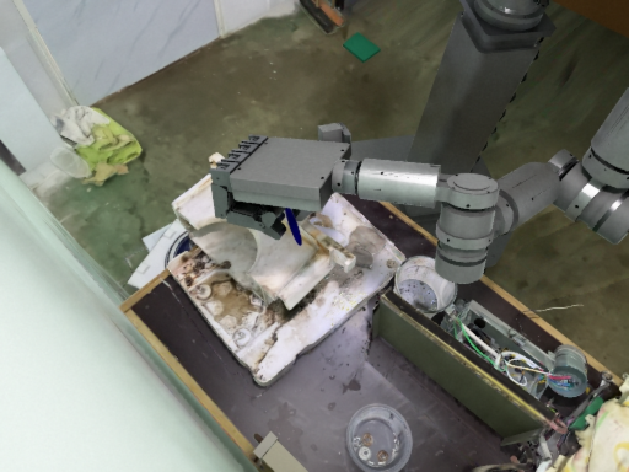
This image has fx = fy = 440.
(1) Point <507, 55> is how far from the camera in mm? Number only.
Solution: 900
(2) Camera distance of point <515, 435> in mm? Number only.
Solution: 694
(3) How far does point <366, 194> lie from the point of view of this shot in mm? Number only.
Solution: 525
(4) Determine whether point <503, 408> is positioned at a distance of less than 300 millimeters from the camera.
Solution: No
